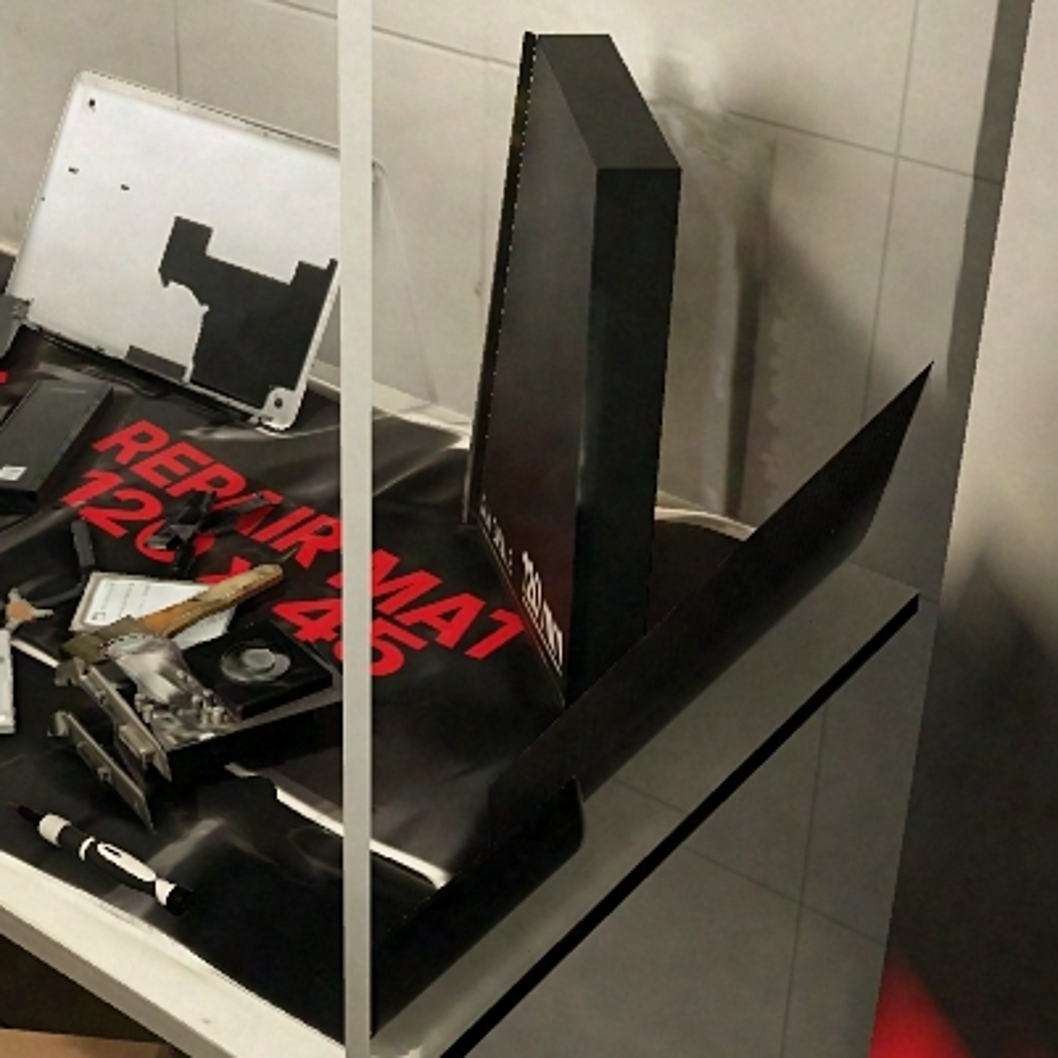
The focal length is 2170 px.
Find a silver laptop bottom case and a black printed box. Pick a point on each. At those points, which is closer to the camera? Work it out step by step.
Silver laptop bottom case: pixel (222, 230), depth: about 171.0 cm
Black printed box: pixel (563, 523), depth: about 129.6 cm
Depths: 129.6 < 171.0
Answer: black printed box
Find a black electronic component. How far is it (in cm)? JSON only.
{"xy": [286, 676], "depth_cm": 129.1}
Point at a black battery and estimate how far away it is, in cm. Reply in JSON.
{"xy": [14, 476], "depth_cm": 156.1}
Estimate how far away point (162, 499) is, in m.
1.568
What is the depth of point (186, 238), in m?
1.728
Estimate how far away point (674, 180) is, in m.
1.169
